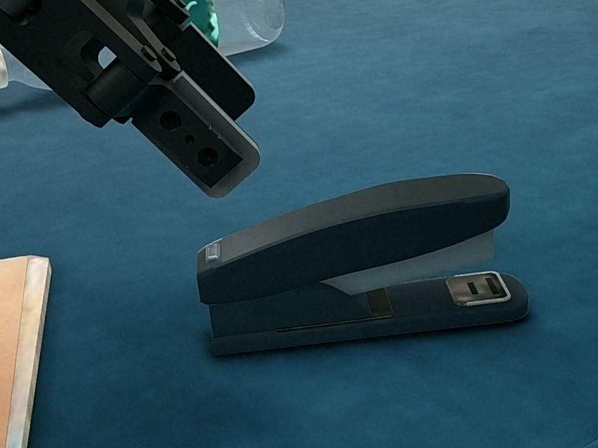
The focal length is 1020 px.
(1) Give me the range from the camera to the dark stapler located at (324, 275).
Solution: 370 millimeters
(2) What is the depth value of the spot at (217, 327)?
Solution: 376 millimeters
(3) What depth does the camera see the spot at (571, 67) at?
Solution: 668 millimeters
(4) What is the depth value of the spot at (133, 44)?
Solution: 284 millimeters
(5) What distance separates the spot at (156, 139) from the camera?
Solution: 318 millimeters
